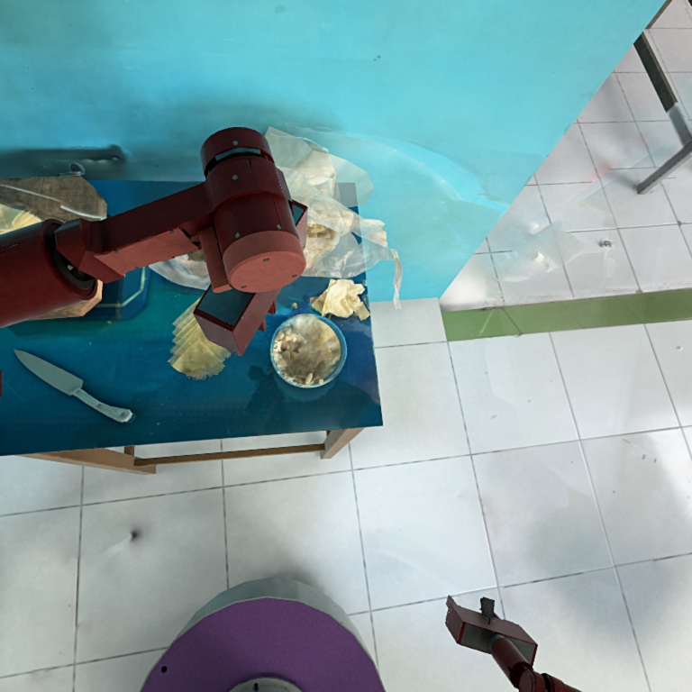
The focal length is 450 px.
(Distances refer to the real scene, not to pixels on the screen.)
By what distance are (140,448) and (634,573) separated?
63.38 inches

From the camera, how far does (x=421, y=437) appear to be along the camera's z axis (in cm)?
150.1

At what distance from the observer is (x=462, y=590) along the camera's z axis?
136.9 centimetres

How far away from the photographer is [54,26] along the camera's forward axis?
595 millimetres

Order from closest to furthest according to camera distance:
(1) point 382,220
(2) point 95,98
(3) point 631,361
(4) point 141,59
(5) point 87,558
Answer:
1. (4) point 141,59
2. (2) point 95,98
3. (1) point 382,220
4. (5) point 87,558
5. (3) point 631,361

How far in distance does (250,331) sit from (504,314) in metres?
1.38

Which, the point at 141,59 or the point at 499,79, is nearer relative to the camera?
the point at 141,59

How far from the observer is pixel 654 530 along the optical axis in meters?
1.50

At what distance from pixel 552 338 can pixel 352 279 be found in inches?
45.41

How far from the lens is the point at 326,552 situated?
1.36 m

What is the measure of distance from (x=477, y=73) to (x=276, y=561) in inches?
51.40

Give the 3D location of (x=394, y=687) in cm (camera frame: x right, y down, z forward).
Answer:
(13.5, 95.8, 127.0)

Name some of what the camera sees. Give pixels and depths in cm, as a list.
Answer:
- fanned pale yellow sheets (196, 368): 72.4 cm
- kitchen knife (31, 360): 69.0 cm

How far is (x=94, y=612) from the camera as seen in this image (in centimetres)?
124.0

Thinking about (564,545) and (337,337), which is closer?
(337,337)

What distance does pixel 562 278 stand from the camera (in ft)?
5.90

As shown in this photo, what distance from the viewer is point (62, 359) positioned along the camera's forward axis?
705mm

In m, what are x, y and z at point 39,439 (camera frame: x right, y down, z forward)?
(-0.451, 0.137, 0.665)
